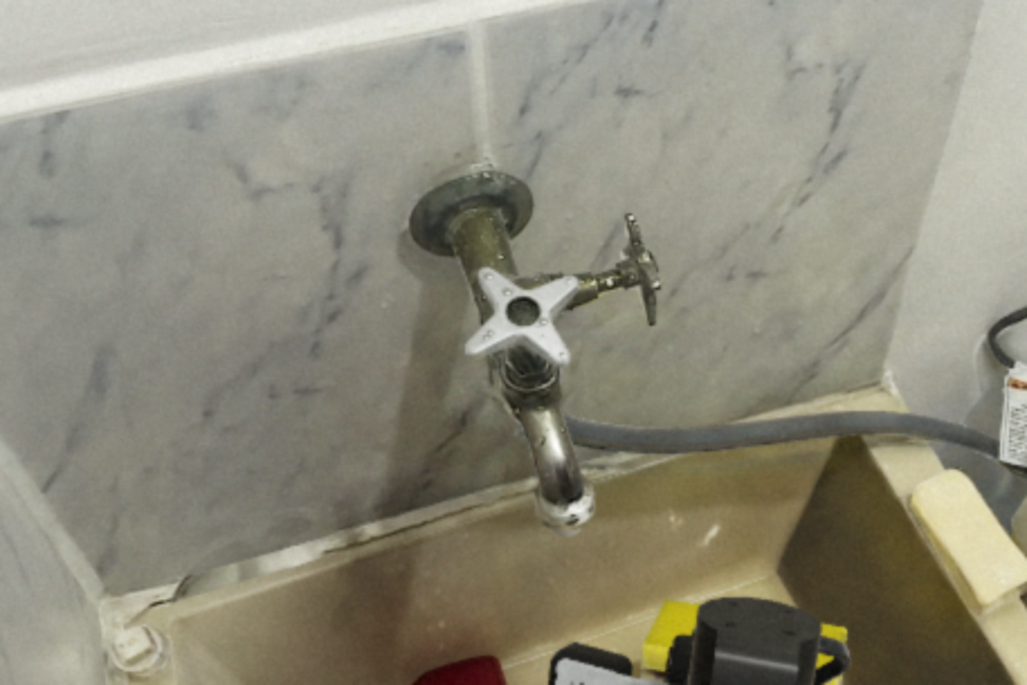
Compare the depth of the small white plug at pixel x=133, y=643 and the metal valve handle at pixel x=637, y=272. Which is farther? The small white plug is more distant.
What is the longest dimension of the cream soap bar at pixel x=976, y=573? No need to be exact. Probably 0.09 m.
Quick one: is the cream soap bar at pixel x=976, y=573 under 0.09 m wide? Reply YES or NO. YES.
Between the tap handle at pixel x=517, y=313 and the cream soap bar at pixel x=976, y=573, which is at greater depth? I think the cream soap bar.
